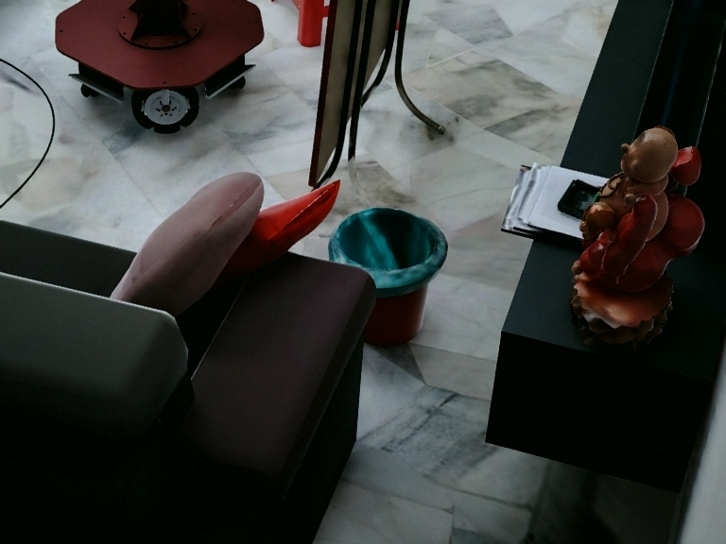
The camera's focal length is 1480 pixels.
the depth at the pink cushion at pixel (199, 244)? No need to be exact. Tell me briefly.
It's about 2.9 m away.

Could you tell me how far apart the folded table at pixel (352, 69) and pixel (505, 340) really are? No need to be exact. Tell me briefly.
Somewhere around 1.1 m.

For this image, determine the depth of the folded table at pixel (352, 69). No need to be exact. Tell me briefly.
Estimated at 3.9 m.

